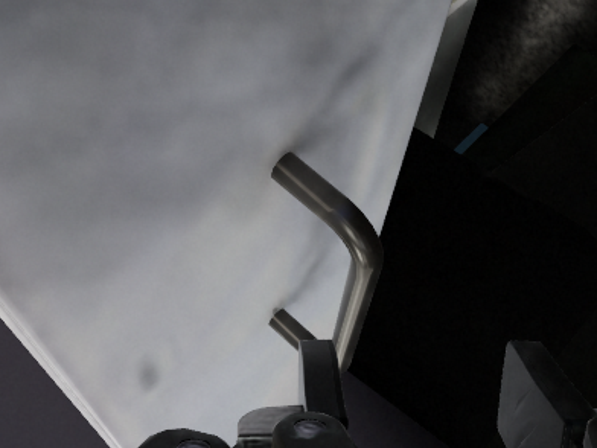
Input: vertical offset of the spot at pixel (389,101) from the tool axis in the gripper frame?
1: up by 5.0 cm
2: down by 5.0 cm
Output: 1: up by 5.0 cm
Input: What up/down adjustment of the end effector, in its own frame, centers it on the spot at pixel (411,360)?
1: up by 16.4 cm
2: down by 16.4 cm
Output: 2: down by 16.4 cm
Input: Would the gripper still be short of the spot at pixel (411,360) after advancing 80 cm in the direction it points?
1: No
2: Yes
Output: 1: No
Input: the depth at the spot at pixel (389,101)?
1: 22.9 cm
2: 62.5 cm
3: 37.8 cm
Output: 1: 22.9 cm
